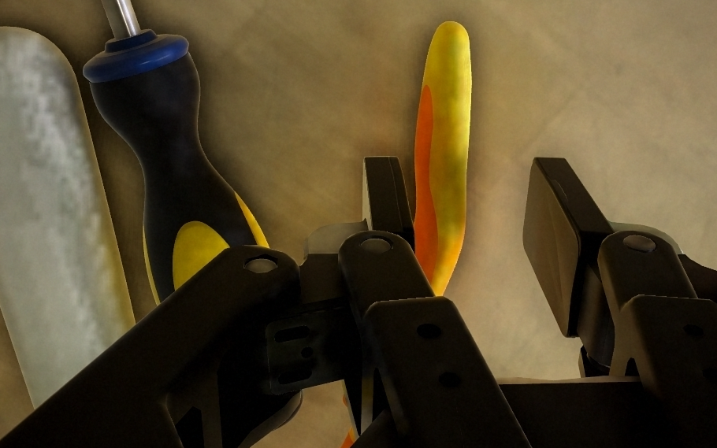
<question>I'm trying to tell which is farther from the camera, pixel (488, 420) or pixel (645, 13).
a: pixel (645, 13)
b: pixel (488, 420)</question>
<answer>a</answer>
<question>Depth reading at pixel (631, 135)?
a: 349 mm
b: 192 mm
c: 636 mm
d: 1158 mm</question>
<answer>b</answer>
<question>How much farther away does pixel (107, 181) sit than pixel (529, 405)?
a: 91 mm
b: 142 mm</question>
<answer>a</answer>
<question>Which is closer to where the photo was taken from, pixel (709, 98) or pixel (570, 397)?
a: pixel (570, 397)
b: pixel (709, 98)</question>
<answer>a</answer>
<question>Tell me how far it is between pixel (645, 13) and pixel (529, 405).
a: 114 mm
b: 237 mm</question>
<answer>a</answer>
